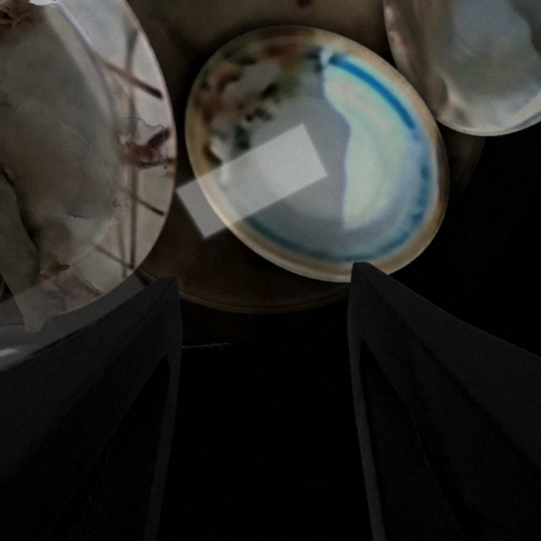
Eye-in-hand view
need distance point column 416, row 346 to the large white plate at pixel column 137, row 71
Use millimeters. 197 mm
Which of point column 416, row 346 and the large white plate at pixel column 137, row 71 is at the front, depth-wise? point column 416, row 346
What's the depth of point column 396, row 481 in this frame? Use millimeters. 82 mm
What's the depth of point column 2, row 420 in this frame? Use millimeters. 49 mm
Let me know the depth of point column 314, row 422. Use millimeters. 312 mm
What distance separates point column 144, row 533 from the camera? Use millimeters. 81 mm
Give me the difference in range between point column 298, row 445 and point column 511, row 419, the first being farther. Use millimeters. 261 mm
